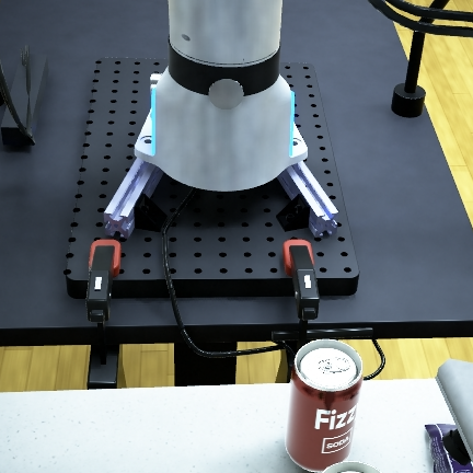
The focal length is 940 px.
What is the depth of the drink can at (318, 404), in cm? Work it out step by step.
Actual size ~ 5.4 cm
Opposite edges: (289, 401), (357, 409)
Size in the image = sqrt((357 - 289)**2 + (409 - 401)**2) = 68 px
Depth = focal length * actual size / size in the image = 940 * 5.4 / 68 = 74.6 cm
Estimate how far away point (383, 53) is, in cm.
142.2
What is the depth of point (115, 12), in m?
1.438
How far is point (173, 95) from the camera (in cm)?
95.1
